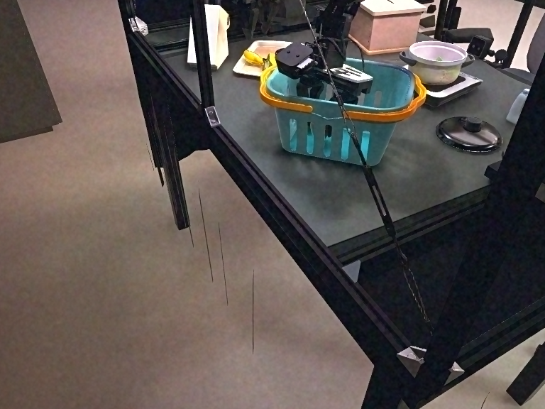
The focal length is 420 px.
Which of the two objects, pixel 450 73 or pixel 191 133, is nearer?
pixel 450 73

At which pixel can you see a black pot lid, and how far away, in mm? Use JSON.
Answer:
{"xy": [464, 128], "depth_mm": 787}

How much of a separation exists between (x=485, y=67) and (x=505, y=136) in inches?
13.02

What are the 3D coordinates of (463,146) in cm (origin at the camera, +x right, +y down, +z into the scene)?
(34.7, -10.5, 76.2)

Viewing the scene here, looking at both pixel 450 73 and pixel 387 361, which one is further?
pixel 450 73

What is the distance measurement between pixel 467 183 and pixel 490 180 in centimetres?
4.3

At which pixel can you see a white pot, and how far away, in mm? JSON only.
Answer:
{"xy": [427, 57], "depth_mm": 947}

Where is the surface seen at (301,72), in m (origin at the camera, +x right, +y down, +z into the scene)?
(0.042, -0.193, 0.611)

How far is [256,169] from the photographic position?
27.39 inches

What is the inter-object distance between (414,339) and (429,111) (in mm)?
555

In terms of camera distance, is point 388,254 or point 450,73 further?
point 450,73

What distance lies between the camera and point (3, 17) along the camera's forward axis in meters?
1.865

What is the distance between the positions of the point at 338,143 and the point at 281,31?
69.0 centimetres

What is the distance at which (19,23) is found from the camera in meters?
1.906

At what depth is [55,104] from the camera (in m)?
2.185

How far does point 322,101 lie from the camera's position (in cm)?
64.3

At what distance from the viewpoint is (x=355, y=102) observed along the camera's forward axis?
711 millimetres

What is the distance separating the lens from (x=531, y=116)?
0.792 ft

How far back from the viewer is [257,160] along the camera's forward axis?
2.449 feet
